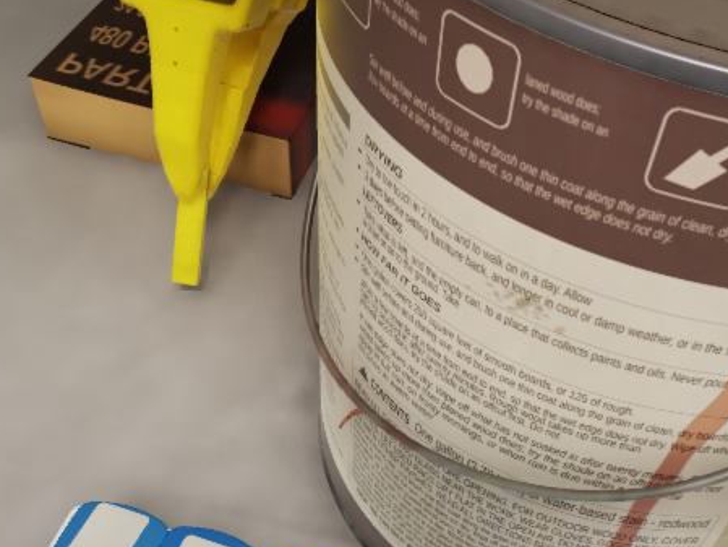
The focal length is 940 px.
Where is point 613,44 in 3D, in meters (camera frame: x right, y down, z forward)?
(0.033, -0.030, 0.125)

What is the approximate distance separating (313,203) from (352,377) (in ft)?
0.169

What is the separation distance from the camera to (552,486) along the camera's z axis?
0.199 meters

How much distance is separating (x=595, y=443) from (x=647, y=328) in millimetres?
36

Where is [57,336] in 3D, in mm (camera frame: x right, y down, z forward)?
(-104, 23, 334)

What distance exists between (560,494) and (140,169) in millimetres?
257

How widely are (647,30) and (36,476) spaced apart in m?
0.236

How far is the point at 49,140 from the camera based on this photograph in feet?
1.335

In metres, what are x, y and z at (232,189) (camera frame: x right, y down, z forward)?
(-0.052, -0.033, 0.390)

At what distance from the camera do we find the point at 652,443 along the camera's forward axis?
17.9 cm

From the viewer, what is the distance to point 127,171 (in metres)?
0.395

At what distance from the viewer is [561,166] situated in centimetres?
14.4

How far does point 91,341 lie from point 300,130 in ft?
0.372

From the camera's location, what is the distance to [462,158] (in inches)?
6.16

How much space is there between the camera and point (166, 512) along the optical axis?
28.5 cm

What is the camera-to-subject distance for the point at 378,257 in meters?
0.194

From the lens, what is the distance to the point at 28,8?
1.546 feet
